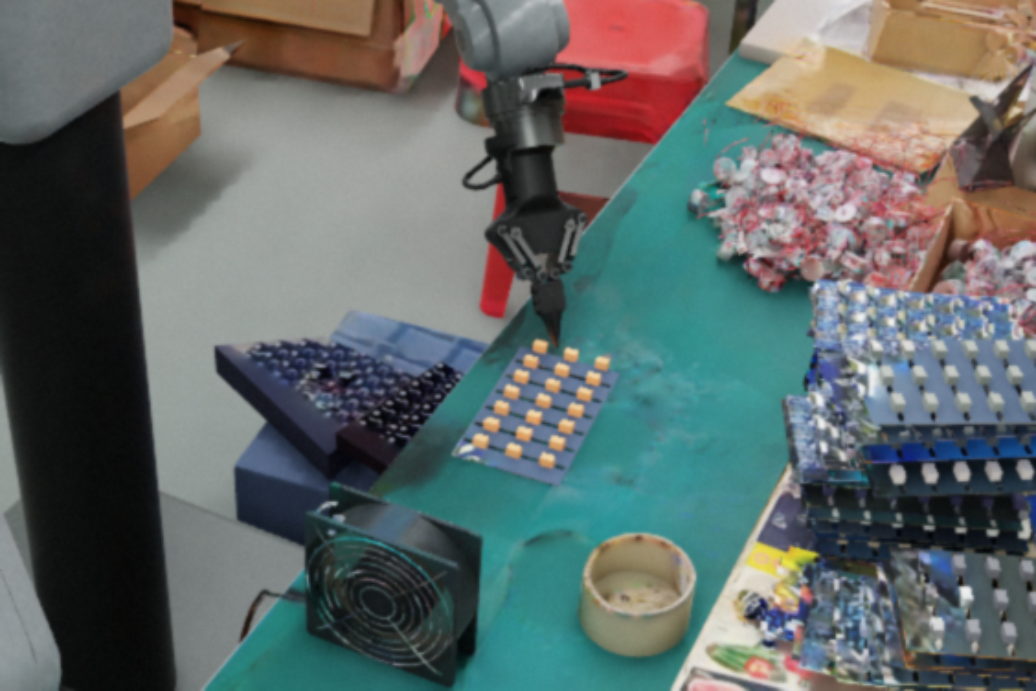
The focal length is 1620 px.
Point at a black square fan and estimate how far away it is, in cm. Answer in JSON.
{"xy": [390, 594], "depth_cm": 113.7}
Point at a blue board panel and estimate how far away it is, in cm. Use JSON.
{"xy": [528, 449], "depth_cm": 137.4}
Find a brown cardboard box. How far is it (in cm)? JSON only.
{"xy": [939, 11], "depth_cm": 210.3}
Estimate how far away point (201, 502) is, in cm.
235.2
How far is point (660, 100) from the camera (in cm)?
254.5
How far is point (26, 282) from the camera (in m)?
1.38
